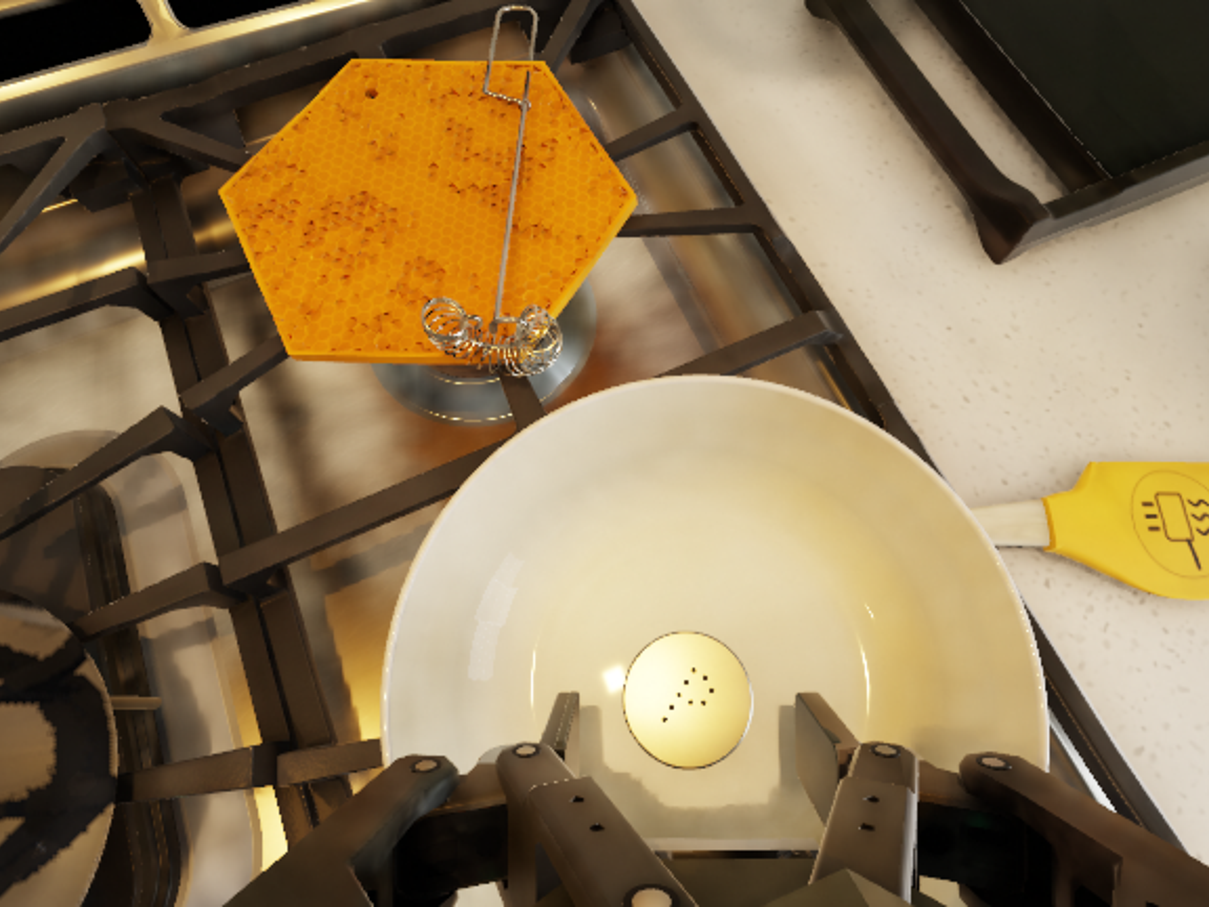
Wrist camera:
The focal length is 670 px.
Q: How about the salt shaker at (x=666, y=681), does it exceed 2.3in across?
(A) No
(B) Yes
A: (A) No
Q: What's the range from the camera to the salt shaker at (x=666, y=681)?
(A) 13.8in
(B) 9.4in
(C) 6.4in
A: (C) 6.4in
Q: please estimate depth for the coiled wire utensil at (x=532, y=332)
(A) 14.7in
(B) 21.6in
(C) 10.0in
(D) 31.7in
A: (C) 10.0in
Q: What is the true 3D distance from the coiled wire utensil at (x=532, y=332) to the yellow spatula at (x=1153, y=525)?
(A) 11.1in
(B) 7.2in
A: (A) 11.1in
